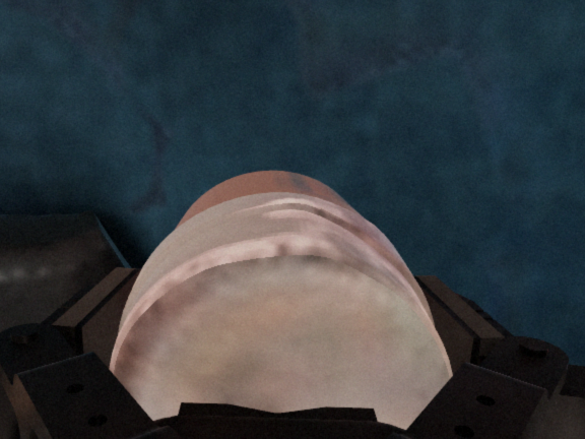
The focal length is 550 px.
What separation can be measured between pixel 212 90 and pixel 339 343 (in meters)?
0.186

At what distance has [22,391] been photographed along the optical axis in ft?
0.260

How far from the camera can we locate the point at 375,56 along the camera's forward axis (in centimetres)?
25.8

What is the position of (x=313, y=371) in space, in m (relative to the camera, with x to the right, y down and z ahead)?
(0.004, 0.027, 0.100)

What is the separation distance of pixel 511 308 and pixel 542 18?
0.142 meters

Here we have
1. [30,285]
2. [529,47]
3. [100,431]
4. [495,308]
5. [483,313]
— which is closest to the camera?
[100,431]

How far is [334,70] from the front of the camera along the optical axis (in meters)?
0.259

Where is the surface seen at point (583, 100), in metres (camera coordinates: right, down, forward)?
(0.135, -0.056, 0.267)

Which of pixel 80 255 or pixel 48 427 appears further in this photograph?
pixel 80 255

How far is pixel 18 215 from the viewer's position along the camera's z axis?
26.8 cm

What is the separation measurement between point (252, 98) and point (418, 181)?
0.091 meters

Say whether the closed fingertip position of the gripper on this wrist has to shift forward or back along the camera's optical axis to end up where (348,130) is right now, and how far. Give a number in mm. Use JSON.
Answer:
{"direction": "forward", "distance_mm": 113}

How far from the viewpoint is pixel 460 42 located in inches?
10.14

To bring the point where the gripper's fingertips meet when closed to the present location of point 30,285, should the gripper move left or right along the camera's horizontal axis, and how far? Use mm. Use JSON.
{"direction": "left", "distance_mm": 107}

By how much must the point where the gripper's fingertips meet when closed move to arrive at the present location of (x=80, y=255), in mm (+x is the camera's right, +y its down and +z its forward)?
(-88, -6, 83)

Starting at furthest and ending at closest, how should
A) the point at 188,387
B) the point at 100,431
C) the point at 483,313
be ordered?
the point at 483,313, the point at 188,387, the point at 100,431

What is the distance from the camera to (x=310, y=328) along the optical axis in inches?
3.85

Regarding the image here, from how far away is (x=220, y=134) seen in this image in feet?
0.870

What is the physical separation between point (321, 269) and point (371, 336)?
0.051 ft

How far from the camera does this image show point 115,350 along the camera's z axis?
0.099 m

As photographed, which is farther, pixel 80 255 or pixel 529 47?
pixel 529 47

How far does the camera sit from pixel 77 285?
0.231m

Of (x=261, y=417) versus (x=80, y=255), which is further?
(x=80, y=255)

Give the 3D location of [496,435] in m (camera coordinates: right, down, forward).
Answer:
(0.026, 0.028, 0.074)

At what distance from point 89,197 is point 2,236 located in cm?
4.5

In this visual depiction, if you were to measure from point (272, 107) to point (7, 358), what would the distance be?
0.622ft

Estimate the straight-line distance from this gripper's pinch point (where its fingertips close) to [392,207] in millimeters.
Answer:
139
